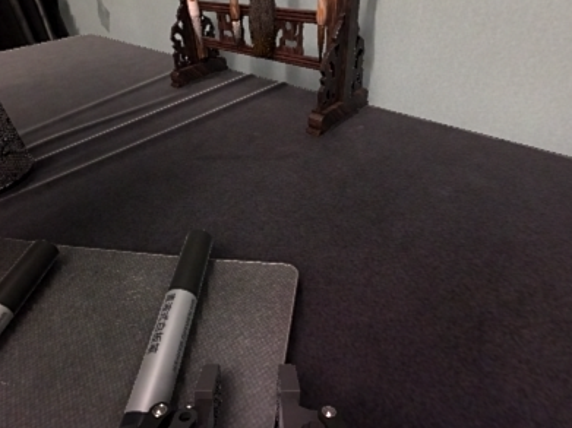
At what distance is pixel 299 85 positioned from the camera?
0.478 meters

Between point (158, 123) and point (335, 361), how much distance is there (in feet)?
1.123

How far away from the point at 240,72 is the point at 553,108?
1.323 ft

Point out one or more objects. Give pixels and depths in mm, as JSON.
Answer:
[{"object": "black mesh pen holder", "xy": [15, 176], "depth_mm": 299}, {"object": "dark brown brush rack", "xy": [340, 37], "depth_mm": 322}]

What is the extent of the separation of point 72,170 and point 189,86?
233 mm

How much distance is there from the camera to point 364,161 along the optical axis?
0.322 metres

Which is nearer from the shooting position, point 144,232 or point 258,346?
point 258,346

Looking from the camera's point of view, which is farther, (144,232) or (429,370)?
(144,232)

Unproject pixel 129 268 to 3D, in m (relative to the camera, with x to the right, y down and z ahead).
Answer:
(-0.103, 0.035, 0.215)

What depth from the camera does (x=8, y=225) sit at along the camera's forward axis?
0.266m

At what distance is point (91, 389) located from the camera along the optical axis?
6.27 inches

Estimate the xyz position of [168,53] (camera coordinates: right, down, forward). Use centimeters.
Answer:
(-23.0, -31.6, 63.4)

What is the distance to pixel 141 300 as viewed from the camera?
0.645 feet

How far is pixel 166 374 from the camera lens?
14.8 cm

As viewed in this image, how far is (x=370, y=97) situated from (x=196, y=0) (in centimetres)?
26.0

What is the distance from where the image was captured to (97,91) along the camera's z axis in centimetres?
49.4

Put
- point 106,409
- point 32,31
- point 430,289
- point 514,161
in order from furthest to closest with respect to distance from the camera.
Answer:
point 32,31 → point 514,161 → point 430,289 → point 106,409

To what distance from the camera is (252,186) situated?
0.976 feet
